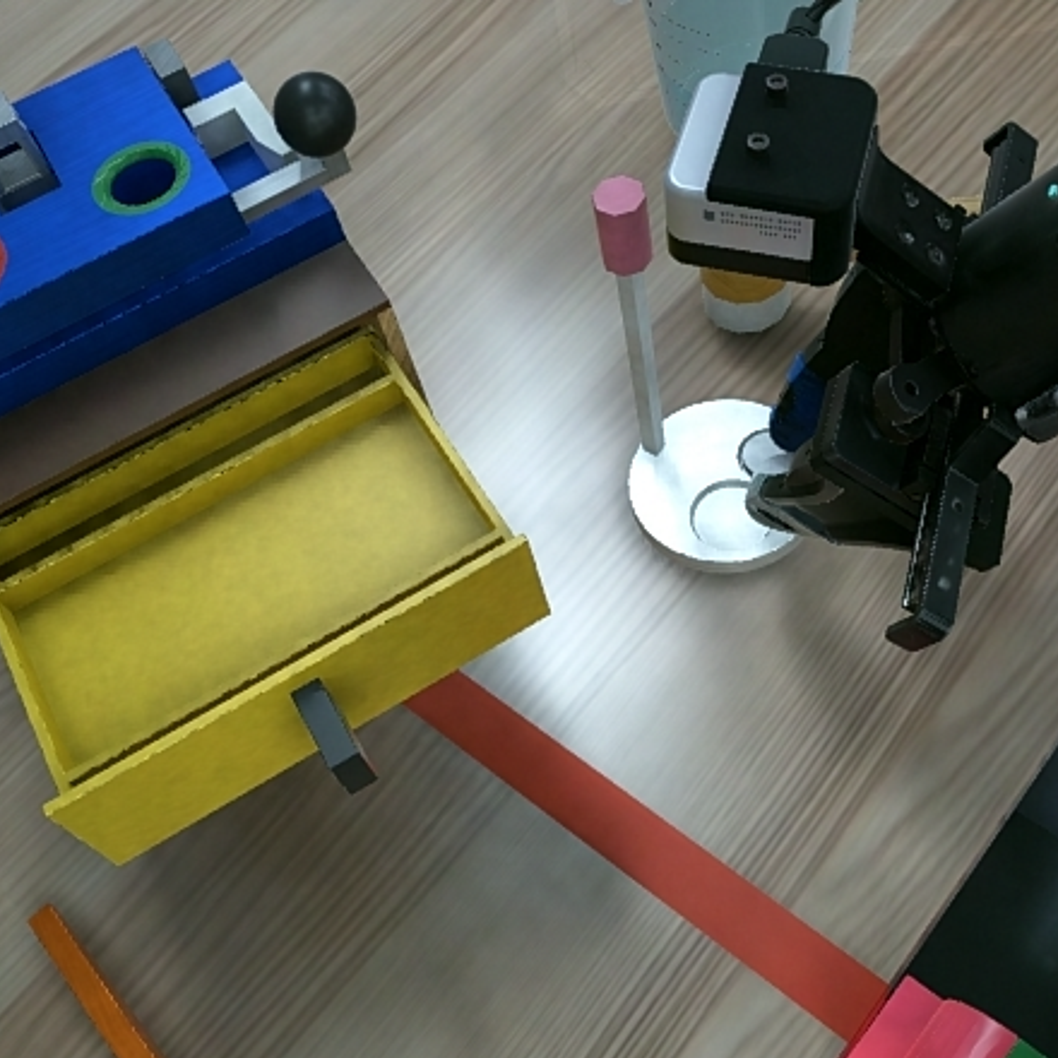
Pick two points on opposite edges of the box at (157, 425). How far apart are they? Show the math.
Physical size ≈ 20.2 cm
Opposite edges: (27, 96), (292, 764)
Size in pixels = √((292 − 27)² + (764 − 96)²) = 719 px
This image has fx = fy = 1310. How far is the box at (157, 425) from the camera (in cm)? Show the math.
Distance = focal length × physical size / size in pixels = 1310 × 20.2 / 719 = 36.8 cm
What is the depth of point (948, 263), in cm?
31.1
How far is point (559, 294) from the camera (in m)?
0.51
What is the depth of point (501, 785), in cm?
41.0
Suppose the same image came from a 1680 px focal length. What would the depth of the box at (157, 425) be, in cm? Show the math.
Distance = focal length × physical size / size in pixels = 1680 × 20.2 / 719 = 47.2 cm
